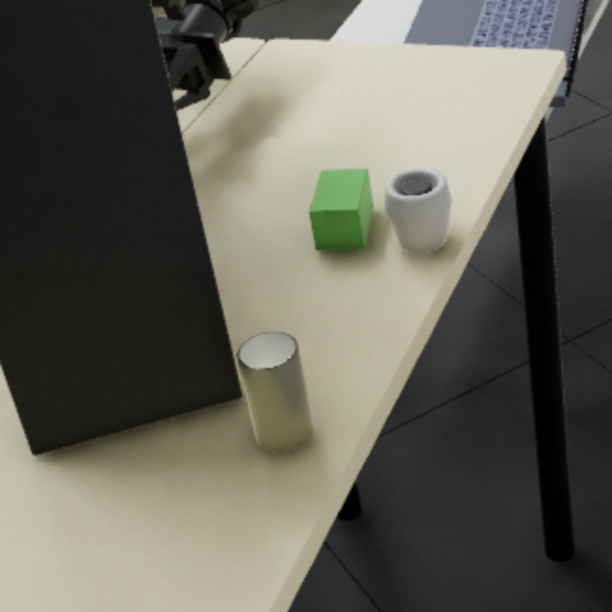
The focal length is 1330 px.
Check which of the green box at pixel <344, 218> and the black computer tower at pixel <74, 316> is farther from the camera. Format: JSON
=> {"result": "green box"}
Which is nearer to us in this shot, pixel <139, 143> or pixel <233, 79>? Format: JSON
=> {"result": "pixel <139, 143>"}
how far is it the black computer tower at pixel <74, 316> to the green box at pixel <344, 218>
Use m. No need to be exact. Format: JSON
=> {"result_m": 0.3}
Compute the depth of the tin at pixel <280, 374> in camera coordinates. Use m. No need to be exact. Format: JSON
=> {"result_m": 1.1}
Depth reading at pixel <209, 558>? Use m. No need to be exact. Format: JSON
=> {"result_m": 1.0}
Can you tell if pixel <466, 517> is more than 0.8 m away from the camera? Format: JSON
=> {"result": true}
Estimate how far from the lens pixel <447, 481> is. Use m. No need to be exact. Format: JSON
=> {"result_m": 2.2}
Which has more distance from the camera: pixel <474, 391> or pixel <256, 231>? Format: JSON
=> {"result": "pixel <474, 391>"}
